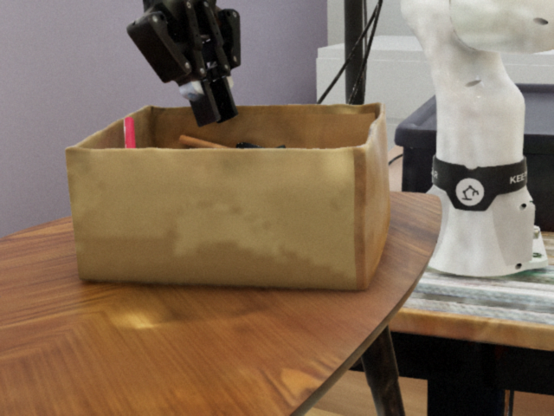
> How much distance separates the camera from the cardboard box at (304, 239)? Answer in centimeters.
Roughly 71.6 centimeters
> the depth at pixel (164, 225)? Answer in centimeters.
Roughly 73.5 centimeters
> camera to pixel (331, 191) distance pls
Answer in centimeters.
Roughly 70.3 centimeters
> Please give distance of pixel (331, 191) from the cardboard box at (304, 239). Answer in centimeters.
Roughly 4.2 centimeters
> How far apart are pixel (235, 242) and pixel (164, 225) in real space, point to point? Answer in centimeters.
Roughly 5.6 centimeters
